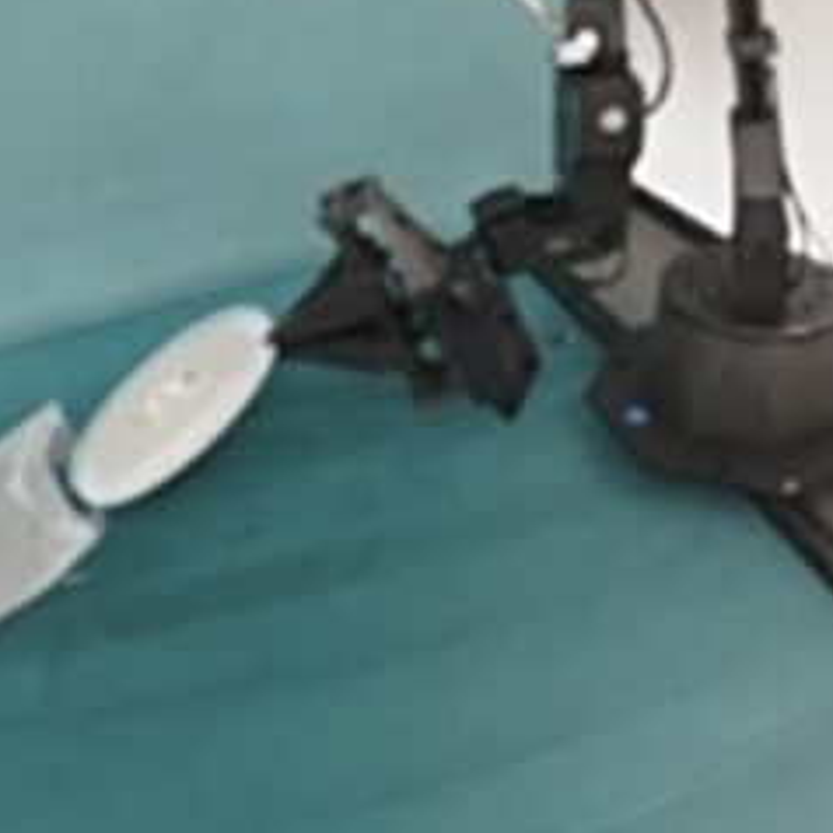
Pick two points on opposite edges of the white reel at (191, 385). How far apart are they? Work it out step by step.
Real size ≈ 17.3 cm
Opposite edges: (81, 496), (262, 315)
Size in pixels = √((262 − 81)² + (496 − 315)²) = 256 px
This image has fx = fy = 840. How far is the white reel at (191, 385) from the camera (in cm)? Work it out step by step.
Distance from the camera = focal length × real size ÷ size in pixels = 840 × 17.3 ÷ 256 = 56.8 cm
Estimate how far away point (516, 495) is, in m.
0.505
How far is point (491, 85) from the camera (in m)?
0.793
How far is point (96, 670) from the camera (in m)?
0.424
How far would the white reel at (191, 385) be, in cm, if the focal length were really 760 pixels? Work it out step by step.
Distance from the camera = focal length × real size ÷ size in pixels = 760 × 17.3 ÷ 256 = 51.4 cm
